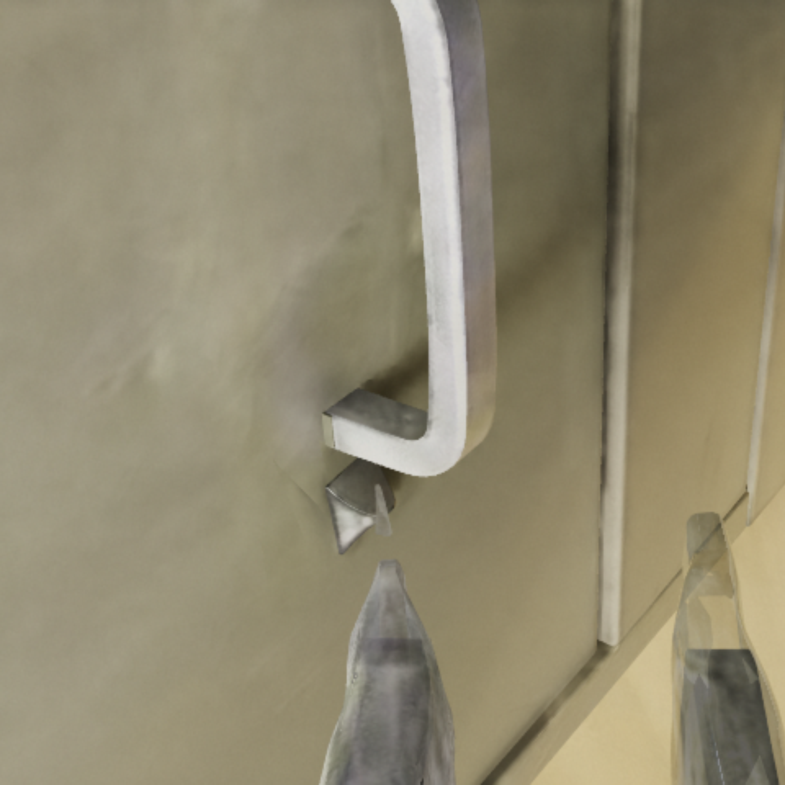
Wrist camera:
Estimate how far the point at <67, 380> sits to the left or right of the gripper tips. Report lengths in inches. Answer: 2.5 inches left
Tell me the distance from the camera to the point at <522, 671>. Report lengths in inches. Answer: 13.7 inches
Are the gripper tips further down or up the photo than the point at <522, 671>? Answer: up
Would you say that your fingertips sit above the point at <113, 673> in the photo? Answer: yes
